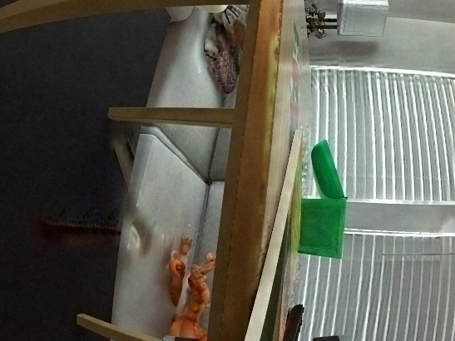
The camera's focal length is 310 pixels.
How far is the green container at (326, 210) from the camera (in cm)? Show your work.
Physical size ≈ 14.0 cm
Opposite edges: (318, 256), (329, 147)
Size in the image = √((329 − 318)² + (256 − 147)²) = 110 px
Depth = focal length × physical size / size in the image = 310 × 14.0 / 110 = 39.5 cm
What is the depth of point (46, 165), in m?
0.523
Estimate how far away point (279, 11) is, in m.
0.161
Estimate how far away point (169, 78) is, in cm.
112.3
